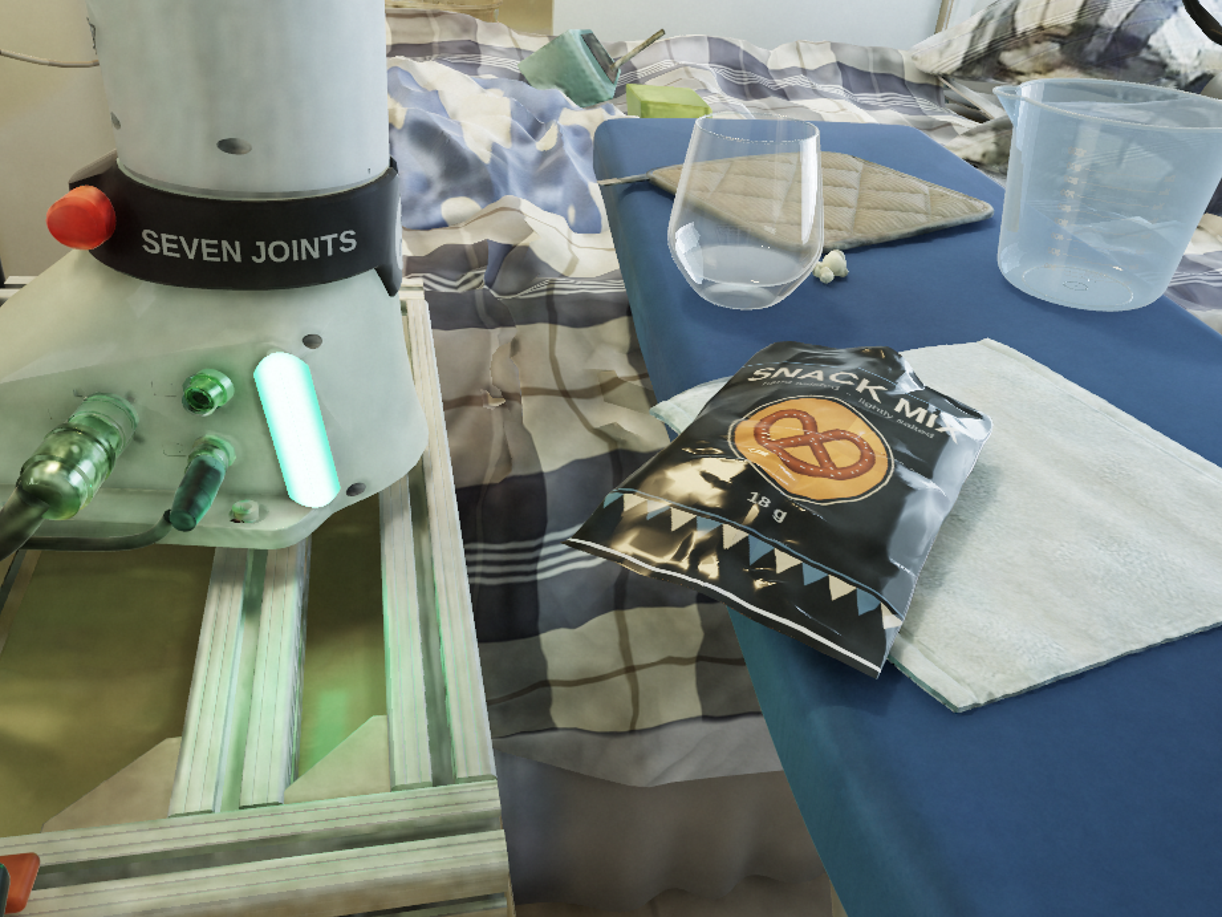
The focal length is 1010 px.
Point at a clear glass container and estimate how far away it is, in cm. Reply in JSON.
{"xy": [756, 235], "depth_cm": 56.8}
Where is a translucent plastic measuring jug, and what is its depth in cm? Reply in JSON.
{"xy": [1074, 190], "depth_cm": 59.3}
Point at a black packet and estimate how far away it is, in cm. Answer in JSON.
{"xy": [796, 470], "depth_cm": 39.4}
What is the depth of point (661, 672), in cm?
102.1
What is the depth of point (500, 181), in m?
1.19
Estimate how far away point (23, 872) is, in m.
0.31
